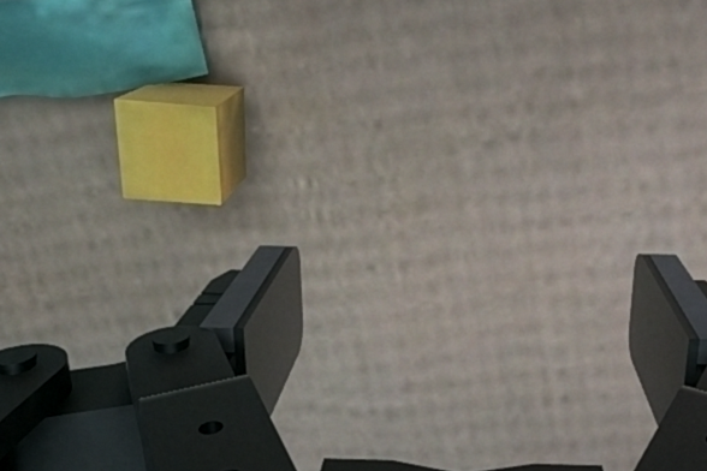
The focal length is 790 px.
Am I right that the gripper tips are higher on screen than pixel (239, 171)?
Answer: No.
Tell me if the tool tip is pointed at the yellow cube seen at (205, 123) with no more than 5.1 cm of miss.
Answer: no
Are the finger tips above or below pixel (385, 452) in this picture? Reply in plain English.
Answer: In the picture, the finger tips are above pixel (385, 452).
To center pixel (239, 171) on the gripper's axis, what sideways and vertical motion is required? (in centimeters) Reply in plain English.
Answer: It's 8.6 cm left and 1.5 cm down.
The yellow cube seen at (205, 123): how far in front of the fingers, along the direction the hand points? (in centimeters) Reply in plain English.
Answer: That'd be 11.7 cm.
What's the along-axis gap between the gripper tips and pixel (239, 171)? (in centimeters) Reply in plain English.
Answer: 14.4 cm in the pointing direction.
